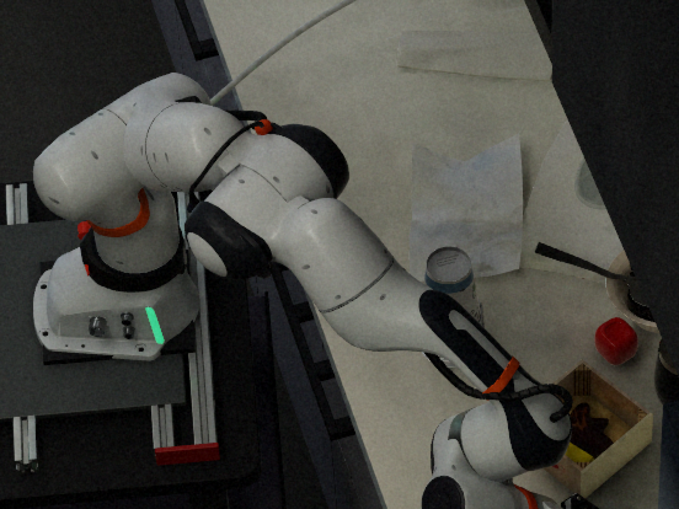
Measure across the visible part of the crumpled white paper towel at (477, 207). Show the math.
Real size ≈ 15.2 cm
Opposite edges: (412, 207), (522, 207)
Size in pixels = 522 − 412 = 110 px
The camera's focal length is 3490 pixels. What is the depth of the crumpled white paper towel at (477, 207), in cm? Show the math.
Depth = focal length × real size ÷ size in pixels = 3490 × 15.2 ÷ 110 = 482.3 cm
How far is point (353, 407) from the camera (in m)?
4.630
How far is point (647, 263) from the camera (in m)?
3.906
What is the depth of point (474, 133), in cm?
489.7
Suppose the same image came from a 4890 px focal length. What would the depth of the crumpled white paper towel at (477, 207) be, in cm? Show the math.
Depth = focal length × real size ÷ size in pixels = 4890 × 15.2 ÷ 110 = 675.7 cm
